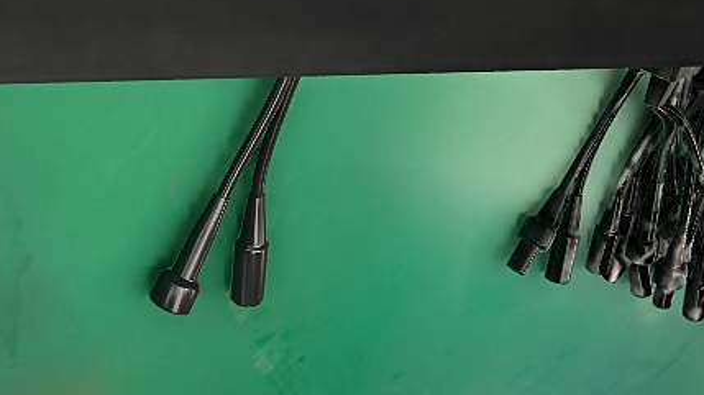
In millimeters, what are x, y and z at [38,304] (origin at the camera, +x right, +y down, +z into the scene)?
(-93, 32, 330)

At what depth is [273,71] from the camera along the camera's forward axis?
0.067 m

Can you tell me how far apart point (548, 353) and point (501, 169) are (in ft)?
0.439

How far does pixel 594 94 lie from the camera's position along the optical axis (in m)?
0.470

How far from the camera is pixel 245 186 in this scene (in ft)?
1.190

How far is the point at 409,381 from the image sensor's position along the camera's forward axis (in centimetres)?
48.0

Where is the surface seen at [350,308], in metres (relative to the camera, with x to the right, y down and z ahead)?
(-0.001, 0.042, 0.430)

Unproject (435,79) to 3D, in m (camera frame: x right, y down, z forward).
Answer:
(0.030, -0.042, 0.400)

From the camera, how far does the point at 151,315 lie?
36.3 centimetres

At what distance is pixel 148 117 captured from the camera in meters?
0.324

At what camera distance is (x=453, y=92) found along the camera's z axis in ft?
1.344

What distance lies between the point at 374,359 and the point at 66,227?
0.171 meters

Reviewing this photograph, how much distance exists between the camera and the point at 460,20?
0.066 m

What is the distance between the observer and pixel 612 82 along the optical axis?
475 millimetres
